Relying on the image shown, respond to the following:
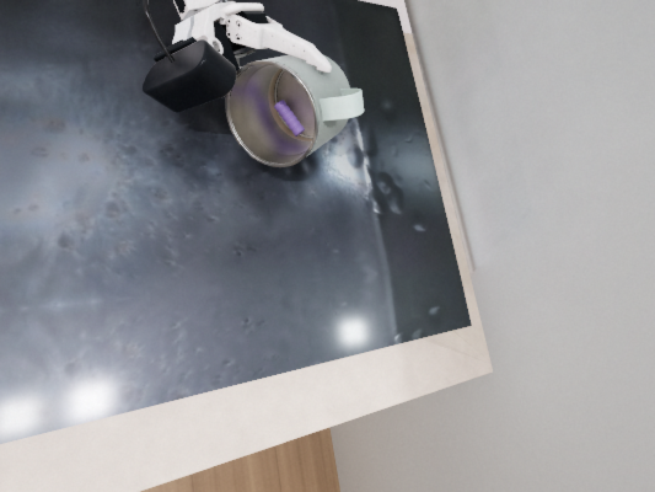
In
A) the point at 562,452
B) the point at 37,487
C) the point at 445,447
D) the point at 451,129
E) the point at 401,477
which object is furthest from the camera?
the point at 401,477

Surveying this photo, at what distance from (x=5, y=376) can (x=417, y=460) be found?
0.59m

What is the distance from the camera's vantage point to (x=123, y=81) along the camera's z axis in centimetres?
36.3

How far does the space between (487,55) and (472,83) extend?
3.2 centimetres

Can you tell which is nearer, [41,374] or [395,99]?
[41,374]

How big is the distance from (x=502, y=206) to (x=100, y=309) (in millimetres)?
409

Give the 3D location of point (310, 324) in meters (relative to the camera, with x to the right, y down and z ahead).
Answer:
(-0.016, 0.080, 0.368)

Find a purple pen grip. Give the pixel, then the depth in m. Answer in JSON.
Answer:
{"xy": [296, 128], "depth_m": 0.372}

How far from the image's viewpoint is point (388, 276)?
410mm

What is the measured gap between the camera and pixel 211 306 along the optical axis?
13.46 inches

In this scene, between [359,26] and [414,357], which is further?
[359,26]

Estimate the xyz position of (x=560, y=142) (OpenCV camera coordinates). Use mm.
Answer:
(221, -98, 319)

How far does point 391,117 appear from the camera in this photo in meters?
0.46

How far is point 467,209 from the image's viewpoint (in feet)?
1.45

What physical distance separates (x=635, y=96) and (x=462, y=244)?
0.773 feet

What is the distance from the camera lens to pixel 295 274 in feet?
1.23

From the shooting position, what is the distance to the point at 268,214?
0.38m

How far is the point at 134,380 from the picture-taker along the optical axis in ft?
1.02
